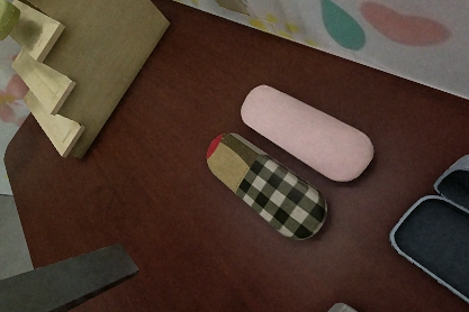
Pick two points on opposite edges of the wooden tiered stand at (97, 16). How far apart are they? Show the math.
Physical span ≈ 24.7 cm
Opposite edges: (17, 41), (150, 0)
Span in the image = √((150 − 17)² + (41 − 0)²) = 139 px
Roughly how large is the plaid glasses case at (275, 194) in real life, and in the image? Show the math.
Physical span ≈ 16.0 cm
Opposite edges: (208, 148), (321, 226)
Span in the image = √((321 − 208)² + (226 − 148)²) = 137 px
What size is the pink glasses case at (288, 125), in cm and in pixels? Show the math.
Physical span ≈ 15.6 cm
Opposite edges: (243, 103), (367, 166)
Span in the image = √((367 − 243)² + (166 − 103)²) = 139 px
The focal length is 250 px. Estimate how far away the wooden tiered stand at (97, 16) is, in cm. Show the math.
Depth = focal length × physical span / span in the image = 250 × 24.7 / 139 = 44.4 cm
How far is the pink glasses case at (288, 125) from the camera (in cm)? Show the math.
Depth = focal length × physical span / span in the image = 250 × 15.6 / 139 = 28.1 cm
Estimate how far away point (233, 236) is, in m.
0.317
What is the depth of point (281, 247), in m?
0.285
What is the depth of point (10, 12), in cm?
36.6
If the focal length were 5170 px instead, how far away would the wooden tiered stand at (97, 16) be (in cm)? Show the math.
Depth = focal length × physical span / span in the image = 5170 × 24.7 / 139 = 918.7 cm
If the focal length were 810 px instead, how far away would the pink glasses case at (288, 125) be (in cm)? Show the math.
Depth = focal length × physical span / span in the image = 810 × 15.6 / 139 = 90.9 cm
